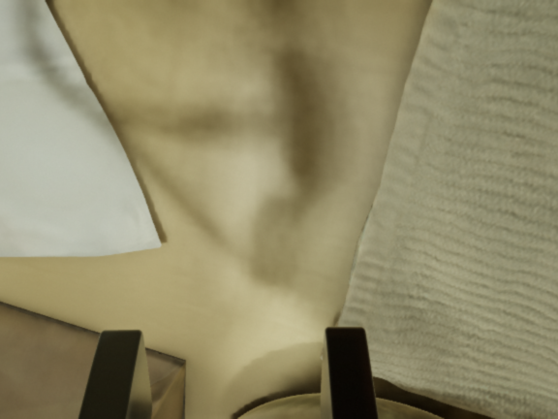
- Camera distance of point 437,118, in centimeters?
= 24.5
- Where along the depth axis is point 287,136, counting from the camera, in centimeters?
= 27.6
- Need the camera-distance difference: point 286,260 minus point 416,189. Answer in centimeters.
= 5.3
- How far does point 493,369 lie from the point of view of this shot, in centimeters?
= 32.0
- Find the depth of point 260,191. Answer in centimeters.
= 29.7
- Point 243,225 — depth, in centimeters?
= 31.1
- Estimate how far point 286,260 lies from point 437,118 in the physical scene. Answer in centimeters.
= 10.2
